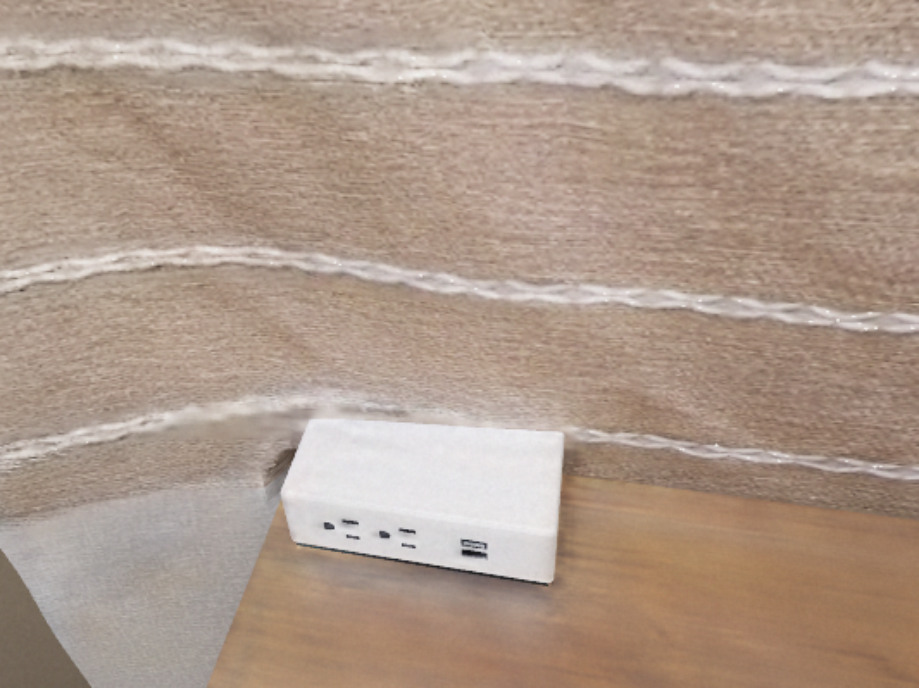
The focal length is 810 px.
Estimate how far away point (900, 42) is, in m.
0.252
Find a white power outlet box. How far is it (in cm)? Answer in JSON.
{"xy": [381, 500], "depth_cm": 40.6}
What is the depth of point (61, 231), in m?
0.379
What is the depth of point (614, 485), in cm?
45.5
